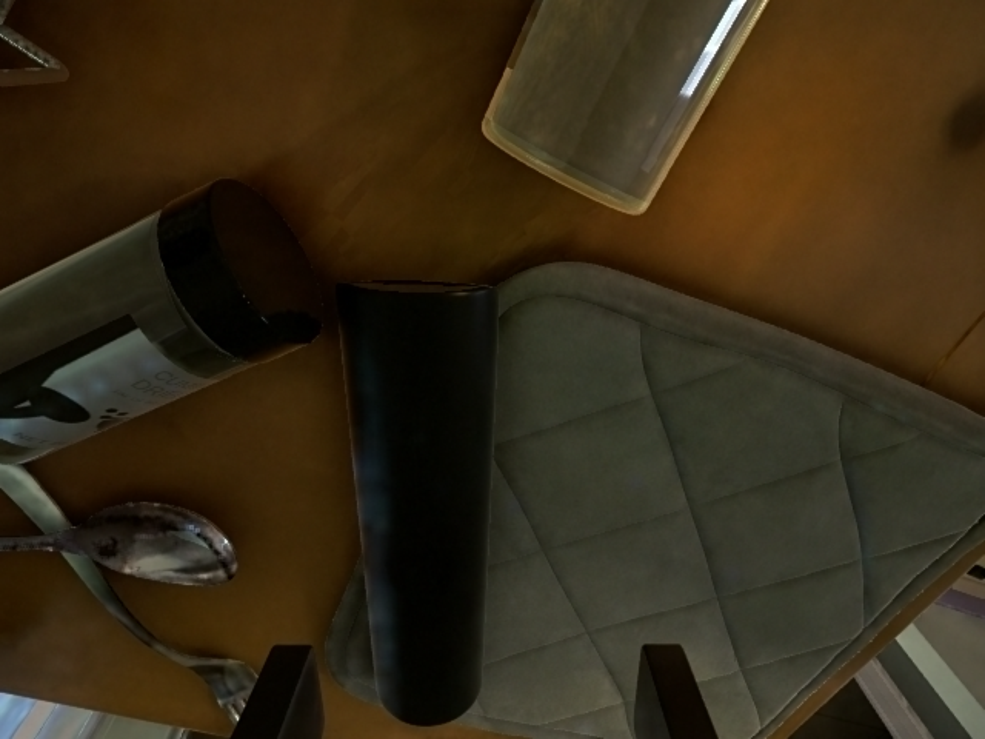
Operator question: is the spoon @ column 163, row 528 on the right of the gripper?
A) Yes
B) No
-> B
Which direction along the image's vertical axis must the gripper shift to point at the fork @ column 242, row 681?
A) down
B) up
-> A
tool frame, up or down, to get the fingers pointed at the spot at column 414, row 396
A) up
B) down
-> A
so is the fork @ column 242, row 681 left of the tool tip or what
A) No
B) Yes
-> B
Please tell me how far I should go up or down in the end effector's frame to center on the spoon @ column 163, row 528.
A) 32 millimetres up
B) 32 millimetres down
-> B
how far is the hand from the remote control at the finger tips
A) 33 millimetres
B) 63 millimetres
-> B
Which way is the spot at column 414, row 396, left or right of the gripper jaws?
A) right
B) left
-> B
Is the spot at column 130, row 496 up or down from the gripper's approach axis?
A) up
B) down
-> B
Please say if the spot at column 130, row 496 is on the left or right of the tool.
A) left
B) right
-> A
